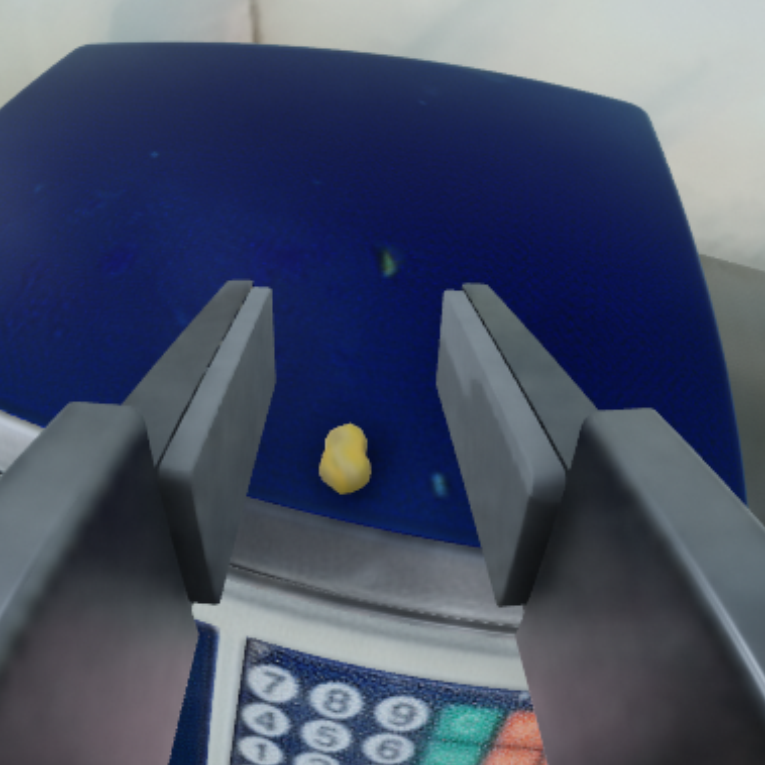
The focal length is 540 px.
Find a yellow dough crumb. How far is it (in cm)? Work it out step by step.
Position in the image: (338, 459)
Edge pixels: (339, 427), (348, 492)
Size in pixels = sqrt((348 - 339)^2 + (492 - 427)^2) = 66 px
Actual size ≈ 1.4 cm
Depth = focal length * actual size / size in pixels = 540 * 1.4 / 66 = 11.5 cm
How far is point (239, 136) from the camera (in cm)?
19.3
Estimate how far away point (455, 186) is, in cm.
17.5
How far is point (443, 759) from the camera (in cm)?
10.9
